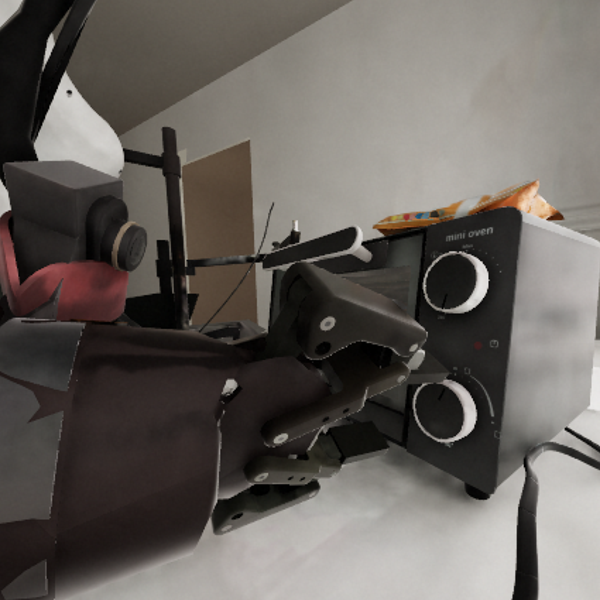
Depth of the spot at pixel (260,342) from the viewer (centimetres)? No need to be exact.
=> 10 centimetres.
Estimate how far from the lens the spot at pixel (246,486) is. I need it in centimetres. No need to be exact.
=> 12 centimetres.
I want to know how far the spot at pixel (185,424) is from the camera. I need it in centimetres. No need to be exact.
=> 8 centimetres.
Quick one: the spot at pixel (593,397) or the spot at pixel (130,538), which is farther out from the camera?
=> The spot at pixel (593,397).
